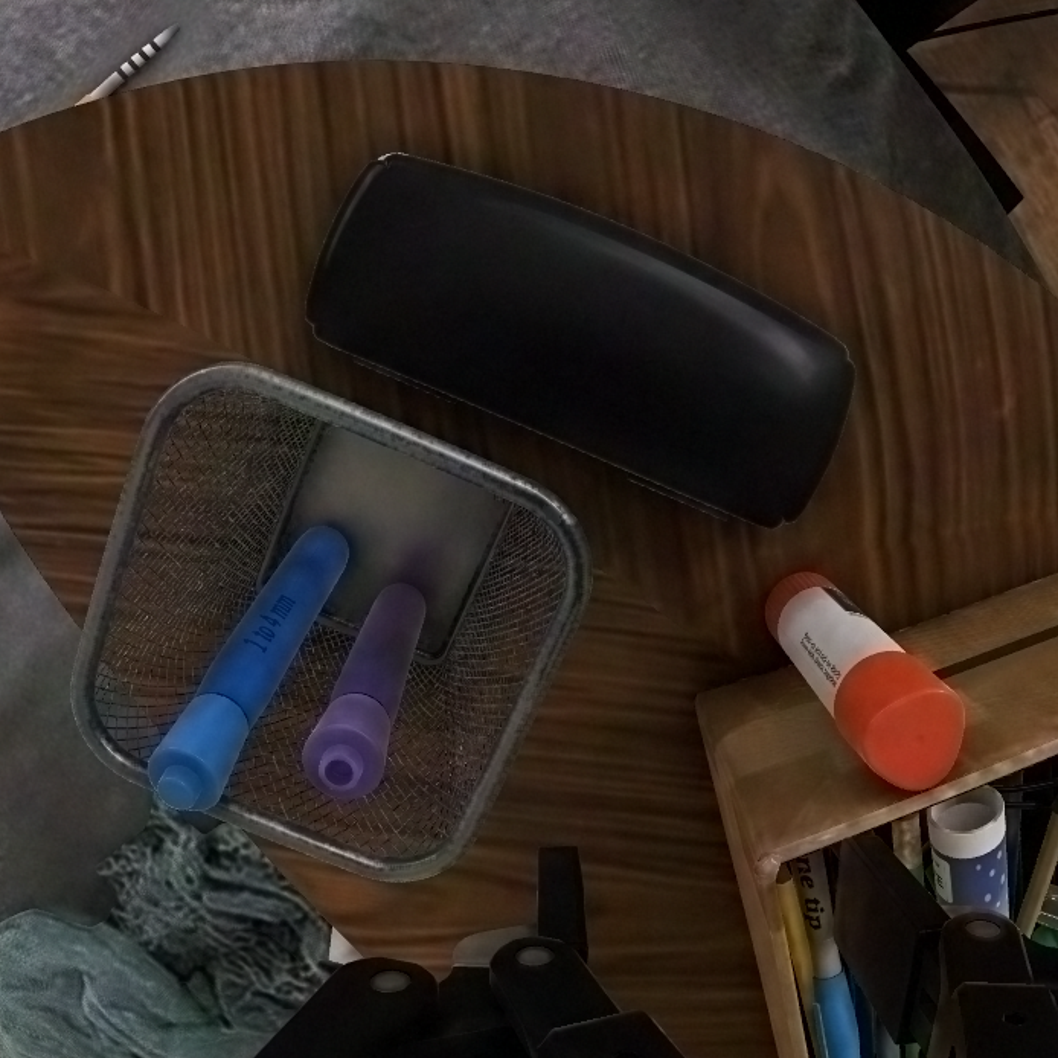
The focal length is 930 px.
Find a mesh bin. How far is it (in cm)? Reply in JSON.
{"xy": [435, 503], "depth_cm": 29.0}
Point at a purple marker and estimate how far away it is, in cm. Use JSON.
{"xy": [380, 659], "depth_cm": 23.4}
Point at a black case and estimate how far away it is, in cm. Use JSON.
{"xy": [587, 307], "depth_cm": 24.1}
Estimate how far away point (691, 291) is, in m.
0.243
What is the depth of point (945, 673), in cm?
26.3
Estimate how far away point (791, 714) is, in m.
0.277
